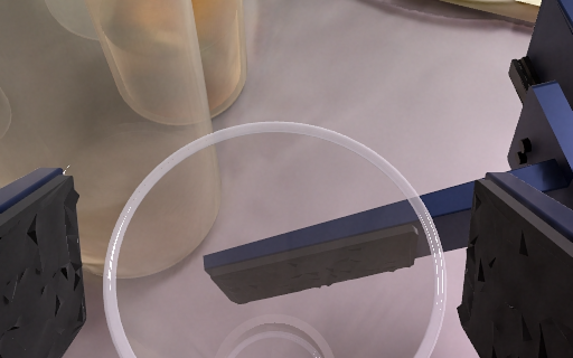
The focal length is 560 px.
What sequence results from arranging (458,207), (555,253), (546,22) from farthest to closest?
(546,22) > (458,207) > (555,253)

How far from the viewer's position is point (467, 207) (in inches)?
5.12

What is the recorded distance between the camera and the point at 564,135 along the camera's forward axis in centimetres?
12.8

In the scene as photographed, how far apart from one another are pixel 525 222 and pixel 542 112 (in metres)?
0.07

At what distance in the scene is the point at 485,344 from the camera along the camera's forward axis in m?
0.08

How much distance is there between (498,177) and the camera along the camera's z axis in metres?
0.08

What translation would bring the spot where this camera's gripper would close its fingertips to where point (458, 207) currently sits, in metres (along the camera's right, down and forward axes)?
(0.042, -0.005, 0.040)

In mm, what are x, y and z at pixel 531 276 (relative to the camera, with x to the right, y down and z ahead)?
(29, 12, 66)

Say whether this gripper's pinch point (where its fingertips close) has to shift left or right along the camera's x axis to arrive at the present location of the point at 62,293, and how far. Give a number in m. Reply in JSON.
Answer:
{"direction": "left", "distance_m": 0.031}

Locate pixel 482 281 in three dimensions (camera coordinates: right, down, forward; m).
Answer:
(0.029, 0.015, 0.082)

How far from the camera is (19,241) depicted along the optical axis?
2.67 inches

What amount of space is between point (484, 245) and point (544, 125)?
0.215 feet

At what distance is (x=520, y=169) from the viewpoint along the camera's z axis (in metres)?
0.13

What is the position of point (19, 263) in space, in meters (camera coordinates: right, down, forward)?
(-0.033, 0.010, 0.068)

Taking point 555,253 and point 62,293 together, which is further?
point 62,293

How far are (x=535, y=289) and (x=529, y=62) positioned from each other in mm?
123

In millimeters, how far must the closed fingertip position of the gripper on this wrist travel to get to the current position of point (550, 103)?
83

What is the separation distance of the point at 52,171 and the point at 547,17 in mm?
132

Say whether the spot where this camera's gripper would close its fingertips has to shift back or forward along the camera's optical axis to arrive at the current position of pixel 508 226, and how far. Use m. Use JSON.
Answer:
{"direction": "back", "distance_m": 0.017}

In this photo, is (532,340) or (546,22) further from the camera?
(546,22)

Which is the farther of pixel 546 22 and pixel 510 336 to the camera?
pixel 546 22

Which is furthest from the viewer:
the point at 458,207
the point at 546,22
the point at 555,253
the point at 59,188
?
the point at 546,22

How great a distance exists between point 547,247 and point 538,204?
0.037ft

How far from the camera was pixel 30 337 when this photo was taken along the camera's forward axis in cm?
7.1

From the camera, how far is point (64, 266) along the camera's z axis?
8.2cm

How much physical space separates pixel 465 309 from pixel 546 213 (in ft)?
0.09

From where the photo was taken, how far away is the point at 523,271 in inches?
2.69
